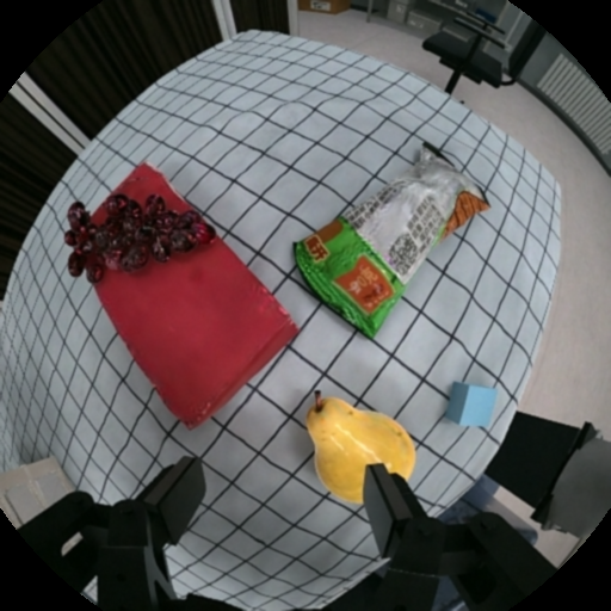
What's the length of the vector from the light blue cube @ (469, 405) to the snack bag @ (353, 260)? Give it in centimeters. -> 15 cm
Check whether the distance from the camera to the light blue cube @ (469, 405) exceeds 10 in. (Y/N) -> N
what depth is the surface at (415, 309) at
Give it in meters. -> 0.21 m
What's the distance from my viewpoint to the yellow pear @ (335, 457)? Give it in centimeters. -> 14 cm
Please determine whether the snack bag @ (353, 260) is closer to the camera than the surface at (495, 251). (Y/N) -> Y
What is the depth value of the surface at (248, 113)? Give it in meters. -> 0.25 m
